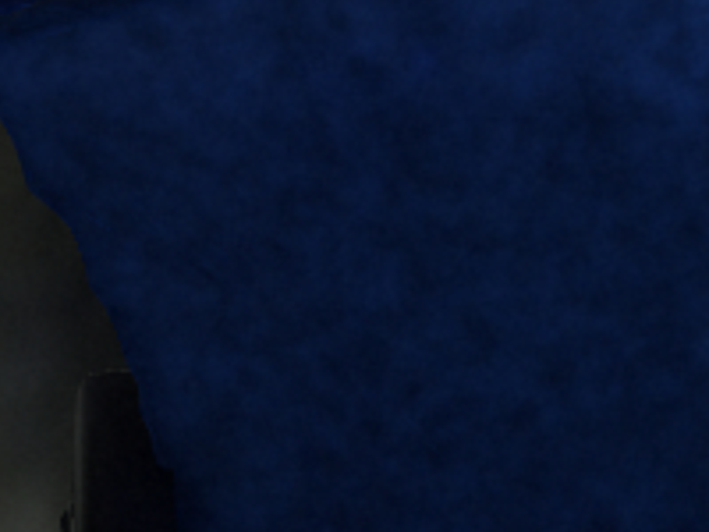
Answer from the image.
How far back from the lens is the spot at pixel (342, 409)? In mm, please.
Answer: Somewhere near 142 mm.
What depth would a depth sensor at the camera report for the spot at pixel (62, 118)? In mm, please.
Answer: Approximately 132 mm.
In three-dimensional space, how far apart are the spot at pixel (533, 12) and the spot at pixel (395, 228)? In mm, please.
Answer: My estimate is 17 mm.
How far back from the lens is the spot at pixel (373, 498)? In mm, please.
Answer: Around 145 mm.
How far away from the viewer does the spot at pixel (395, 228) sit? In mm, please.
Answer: Its depth is about 138 mm.
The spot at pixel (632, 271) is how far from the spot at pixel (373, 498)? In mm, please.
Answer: 24 mm or so.
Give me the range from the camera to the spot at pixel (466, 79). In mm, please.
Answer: Roughly 135 mm from the viewpoint.
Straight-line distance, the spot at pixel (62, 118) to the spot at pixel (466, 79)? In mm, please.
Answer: Straight line: 27 mm.
